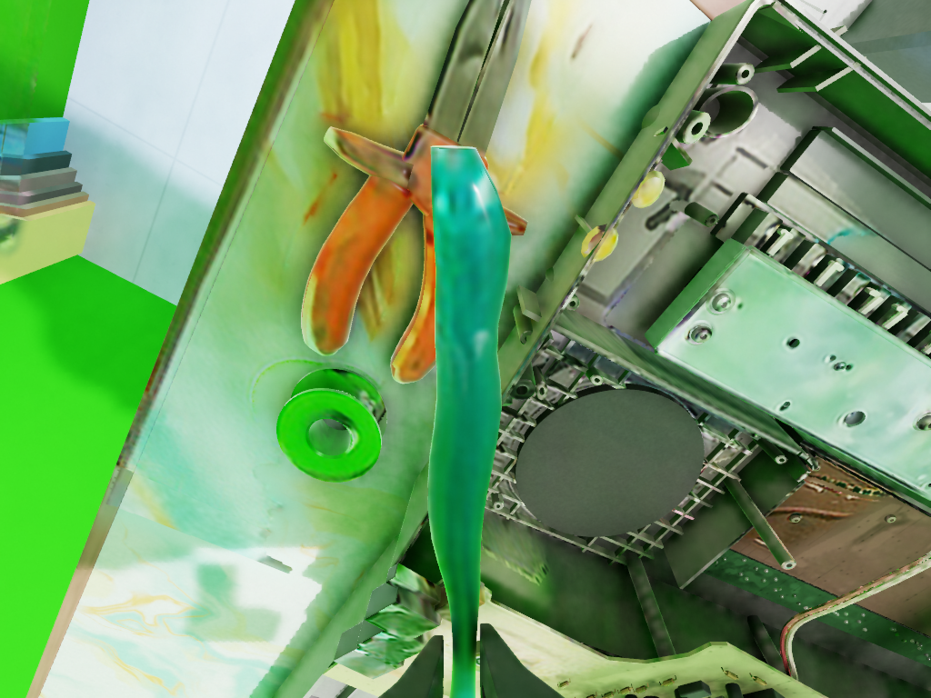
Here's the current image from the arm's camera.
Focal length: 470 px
Fingertips to the pliers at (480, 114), what's the distance? (in cm) Answer in a sentence.
=> That's about 16.4 cm.
does the cable at (906, 573) fall within 9.9 cm of gripper tips
(Y/N)
=> N
